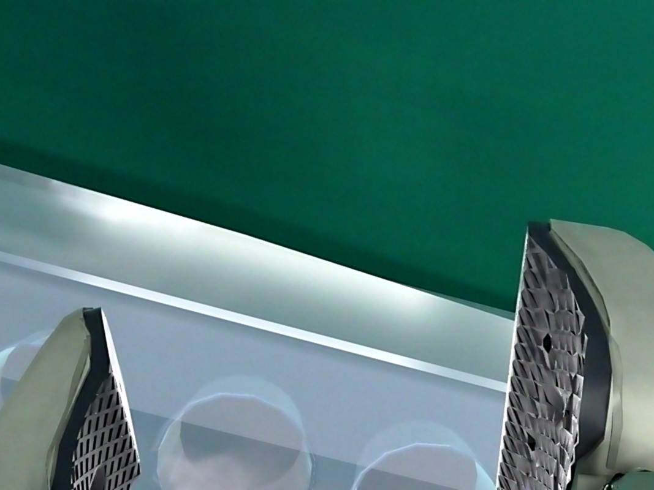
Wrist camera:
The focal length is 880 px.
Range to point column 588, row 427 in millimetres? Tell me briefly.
84 mm from the camera.

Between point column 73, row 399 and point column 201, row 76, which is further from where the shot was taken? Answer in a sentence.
Point column 201, row 76, it's more distant.

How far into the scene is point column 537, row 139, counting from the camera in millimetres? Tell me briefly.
Approximately 180 mm.

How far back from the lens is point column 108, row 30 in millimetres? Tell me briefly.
Close to 175 mm.

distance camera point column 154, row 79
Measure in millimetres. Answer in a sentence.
I'd estimate 177 mm.

